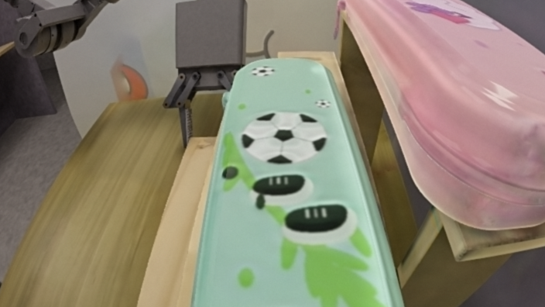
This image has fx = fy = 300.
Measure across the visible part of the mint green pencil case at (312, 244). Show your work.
Real size ~ 6.6 cm
Endpoints: (199, 244), (388, 244)
Size in pixels = 388 - 199 = 189 px
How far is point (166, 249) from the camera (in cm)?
27.9
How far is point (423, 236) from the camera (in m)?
0.115
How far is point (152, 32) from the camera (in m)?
0.541
